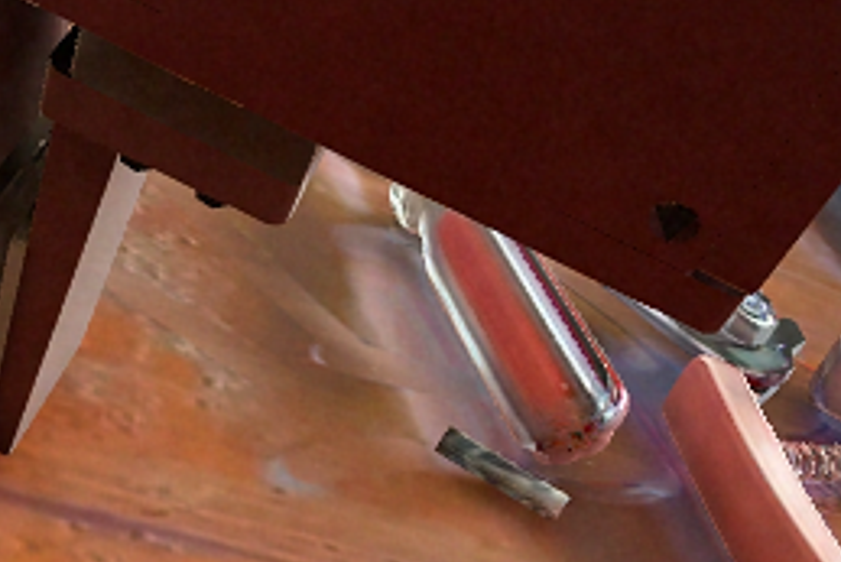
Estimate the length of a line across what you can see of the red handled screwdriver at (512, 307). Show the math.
Physical size ≈ 1.9 cm
Edges: (459, 337), (558, 283)
Apparent size = √((558 − 459)² + (337 − 283)²) = 113 px
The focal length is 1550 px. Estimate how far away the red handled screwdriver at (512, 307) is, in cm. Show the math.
Distance from the camera = focal length × physical size ÷ apparent size = 1550 × 1.9 ÷ 113 = 26.1 cm
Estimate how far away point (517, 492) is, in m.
0.24
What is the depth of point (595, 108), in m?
0.13
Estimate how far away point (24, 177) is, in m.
0.18
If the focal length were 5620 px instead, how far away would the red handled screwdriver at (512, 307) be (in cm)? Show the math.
Distance from the camera = focal length × physical size ÷ apparent size = 5620 × 1.9 ÷ 113 = 94.5 cm
